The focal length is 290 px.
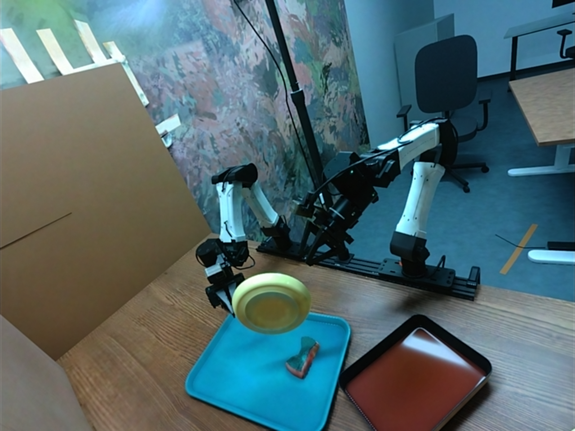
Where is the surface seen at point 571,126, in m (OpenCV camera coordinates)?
(1.307, -0.408, 1.311)

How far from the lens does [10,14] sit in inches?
35.95

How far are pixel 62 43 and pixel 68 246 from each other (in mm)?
730

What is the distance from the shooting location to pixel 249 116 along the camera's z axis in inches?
67.93

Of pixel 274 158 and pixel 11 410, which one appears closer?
pixel 11 410

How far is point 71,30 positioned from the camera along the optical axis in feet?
3.40

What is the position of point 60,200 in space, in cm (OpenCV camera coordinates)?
(-81.7, -5.6, 102.6)

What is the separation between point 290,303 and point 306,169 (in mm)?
1685

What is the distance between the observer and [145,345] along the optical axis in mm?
971

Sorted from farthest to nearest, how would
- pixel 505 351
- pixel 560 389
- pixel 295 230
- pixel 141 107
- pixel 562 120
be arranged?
pixel 295 230
pixel 562 120
pixel 141 107
pixel 505 351
pixel 560 389

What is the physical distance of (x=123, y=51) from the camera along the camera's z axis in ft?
3.84

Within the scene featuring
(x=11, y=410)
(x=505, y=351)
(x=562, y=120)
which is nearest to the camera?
(x=11, y=410)

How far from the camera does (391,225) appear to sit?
2.30 meters

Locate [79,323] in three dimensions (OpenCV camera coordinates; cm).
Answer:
(-79.7, 41.3, 109.4)

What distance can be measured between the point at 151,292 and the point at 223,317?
18.18 inches

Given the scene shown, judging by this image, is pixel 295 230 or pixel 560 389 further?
pixel 295 230

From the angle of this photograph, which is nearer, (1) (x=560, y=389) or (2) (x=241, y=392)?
(1) (x=560, y=389)

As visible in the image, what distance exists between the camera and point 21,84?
944 mm

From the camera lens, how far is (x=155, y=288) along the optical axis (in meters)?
1.25

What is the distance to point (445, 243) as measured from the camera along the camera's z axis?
195.1cm

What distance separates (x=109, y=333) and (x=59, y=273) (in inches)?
11.36

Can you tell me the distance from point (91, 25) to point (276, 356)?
135.0 cm

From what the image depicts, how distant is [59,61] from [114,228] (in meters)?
0.63
